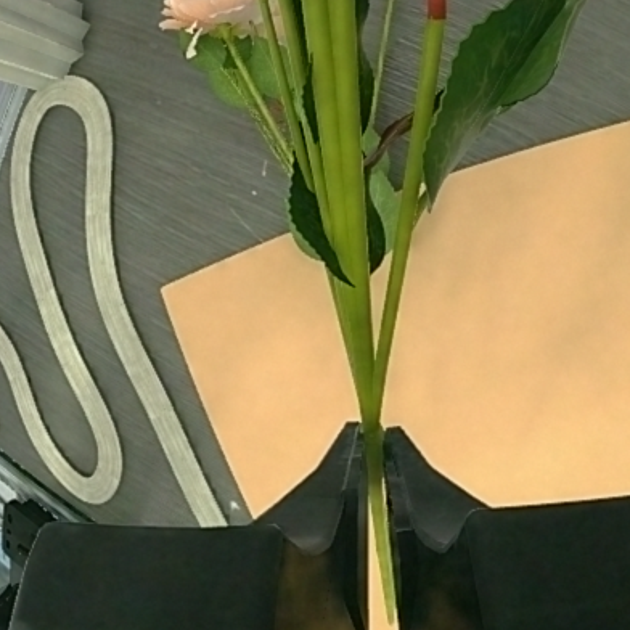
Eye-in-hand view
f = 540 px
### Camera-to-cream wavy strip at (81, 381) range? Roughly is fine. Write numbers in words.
Forty-one centimetres

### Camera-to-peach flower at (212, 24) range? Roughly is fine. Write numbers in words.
Twenty-seven centimetres

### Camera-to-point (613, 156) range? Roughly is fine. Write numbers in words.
Twenty-eight centimetres

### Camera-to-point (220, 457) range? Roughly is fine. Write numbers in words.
Thirty-nine centimetres

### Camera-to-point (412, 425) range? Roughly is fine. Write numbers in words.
Thirty-four centimetres

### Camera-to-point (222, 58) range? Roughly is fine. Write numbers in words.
Twenty-eight centimetres

